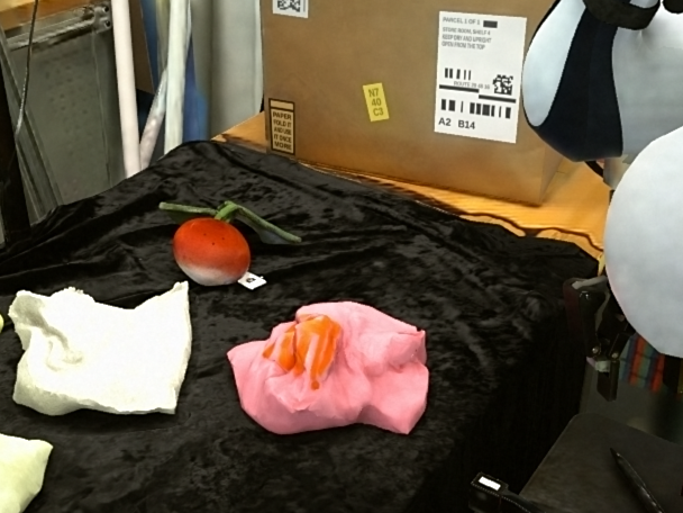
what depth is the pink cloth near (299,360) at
Approx. 77.6 cm.

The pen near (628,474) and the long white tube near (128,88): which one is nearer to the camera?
The pen.

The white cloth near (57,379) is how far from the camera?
Approx. 78.0 cm.

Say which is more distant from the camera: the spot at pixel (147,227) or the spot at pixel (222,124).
The spot at pixel (222,124).

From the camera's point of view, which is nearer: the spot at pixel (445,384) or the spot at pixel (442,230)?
The spot at pixel (445,384).

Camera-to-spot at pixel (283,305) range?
Approx. 95.7 cm.

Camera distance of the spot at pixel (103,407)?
Approx. 78.2 cm.

